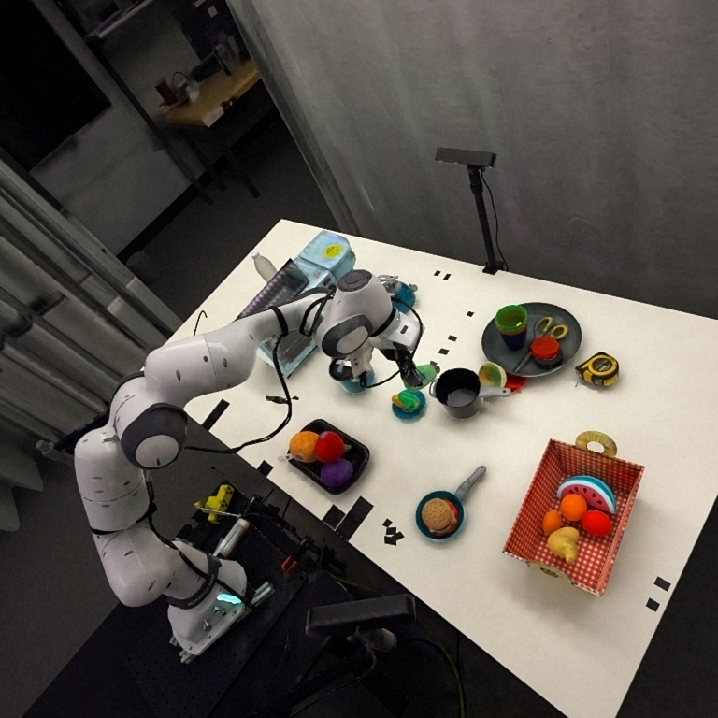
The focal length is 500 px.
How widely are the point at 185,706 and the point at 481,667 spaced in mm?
950

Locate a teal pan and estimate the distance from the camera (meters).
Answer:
[461, 492], 1.161 meters

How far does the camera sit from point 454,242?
2.356 meters

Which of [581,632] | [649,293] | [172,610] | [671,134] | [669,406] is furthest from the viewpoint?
[649,293]

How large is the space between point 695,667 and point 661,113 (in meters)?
1.535

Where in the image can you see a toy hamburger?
(440, 522)

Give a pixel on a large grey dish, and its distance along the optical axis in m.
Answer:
[512, 357], 1.324 m

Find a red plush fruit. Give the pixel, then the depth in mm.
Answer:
[327,449], 1276 mm

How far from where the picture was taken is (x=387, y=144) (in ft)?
6.946

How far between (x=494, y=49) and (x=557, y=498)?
128.2 centimetres

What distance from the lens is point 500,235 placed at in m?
2.094

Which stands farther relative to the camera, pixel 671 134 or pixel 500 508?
pixel 671 134

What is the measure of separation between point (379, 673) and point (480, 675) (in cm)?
32.9

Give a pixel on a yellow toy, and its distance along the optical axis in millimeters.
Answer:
[557,541], 976 millimeters

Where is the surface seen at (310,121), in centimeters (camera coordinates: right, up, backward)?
(-22.4, 110.7, -232.4)

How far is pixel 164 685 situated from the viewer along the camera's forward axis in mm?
1219

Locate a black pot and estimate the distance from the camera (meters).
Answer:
[454, 387], 1.344 meters

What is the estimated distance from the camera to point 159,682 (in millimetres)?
1230

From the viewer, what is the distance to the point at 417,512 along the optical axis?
1.175 m

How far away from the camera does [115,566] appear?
958 mm

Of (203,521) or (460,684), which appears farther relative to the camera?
(460,684)

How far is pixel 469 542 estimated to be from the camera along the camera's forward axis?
3.636 feet

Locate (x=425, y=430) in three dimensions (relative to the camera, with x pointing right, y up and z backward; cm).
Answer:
(17.7, -18.9, -131.9)
